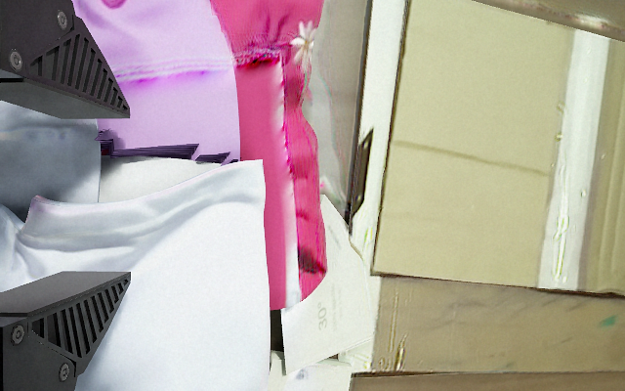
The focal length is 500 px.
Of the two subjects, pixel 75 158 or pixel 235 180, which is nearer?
pixel 75 158

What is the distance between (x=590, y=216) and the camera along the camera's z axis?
0.371 meters

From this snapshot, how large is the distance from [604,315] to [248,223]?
302 mm

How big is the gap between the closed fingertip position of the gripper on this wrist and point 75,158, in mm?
26

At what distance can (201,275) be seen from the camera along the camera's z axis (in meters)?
0.229

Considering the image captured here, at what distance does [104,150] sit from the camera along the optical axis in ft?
0.749

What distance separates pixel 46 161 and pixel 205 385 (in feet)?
0.389

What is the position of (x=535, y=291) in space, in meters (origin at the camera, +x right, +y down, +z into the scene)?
(0.161, 0.069, 0.363)

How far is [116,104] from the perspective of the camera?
7.27 inches

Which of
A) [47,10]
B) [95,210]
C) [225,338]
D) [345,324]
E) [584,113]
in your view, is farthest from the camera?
[584,113]

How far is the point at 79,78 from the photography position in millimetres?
157

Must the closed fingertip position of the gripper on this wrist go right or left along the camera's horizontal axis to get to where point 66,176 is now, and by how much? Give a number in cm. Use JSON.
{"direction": "left", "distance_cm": 2.0}

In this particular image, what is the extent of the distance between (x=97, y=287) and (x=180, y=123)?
0.089 meters

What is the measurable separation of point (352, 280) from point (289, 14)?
161 millimetres

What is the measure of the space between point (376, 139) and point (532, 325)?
18.1 centimetres

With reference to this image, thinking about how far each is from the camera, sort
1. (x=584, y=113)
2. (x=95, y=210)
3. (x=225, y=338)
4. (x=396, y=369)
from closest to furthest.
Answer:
1. (x=95, y=210)
2. (x=225, y=338)
3. (x=396, y=369)
4. (x=584, y=113)

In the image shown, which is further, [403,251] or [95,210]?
[403,251]

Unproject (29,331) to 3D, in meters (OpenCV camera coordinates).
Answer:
(-0.074, 0.035, 0.131)

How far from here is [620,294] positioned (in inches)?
14.98

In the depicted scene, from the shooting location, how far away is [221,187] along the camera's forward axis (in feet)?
0.756

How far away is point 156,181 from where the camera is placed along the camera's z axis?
0.774 feet

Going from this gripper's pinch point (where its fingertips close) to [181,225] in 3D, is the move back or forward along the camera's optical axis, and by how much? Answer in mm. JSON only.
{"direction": "forward", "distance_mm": 27}

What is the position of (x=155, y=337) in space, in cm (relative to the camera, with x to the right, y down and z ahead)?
(-6.9, 6.2, 22.0)

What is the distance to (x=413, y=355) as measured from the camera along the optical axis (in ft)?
1.102

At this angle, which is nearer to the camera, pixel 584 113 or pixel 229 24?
pixel 229 24

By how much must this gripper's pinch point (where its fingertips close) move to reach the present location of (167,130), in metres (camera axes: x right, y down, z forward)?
(0.018, -0.029, 0.027)

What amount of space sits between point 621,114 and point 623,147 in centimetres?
2.4
